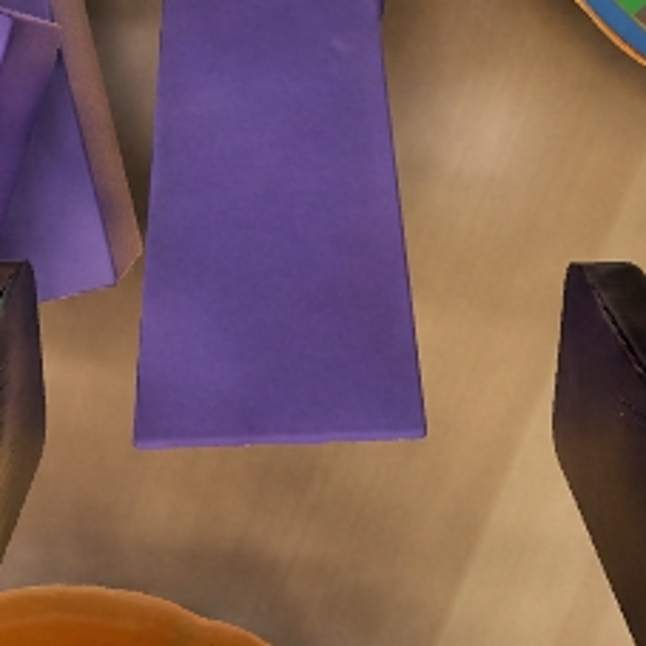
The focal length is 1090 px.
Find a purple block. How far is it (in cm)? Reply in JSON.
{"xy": [323, 359], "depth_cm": 13.9}
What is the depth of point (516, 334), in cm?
24.6
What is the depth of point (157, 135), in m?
0.164
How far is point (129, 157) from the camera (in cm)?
24.2
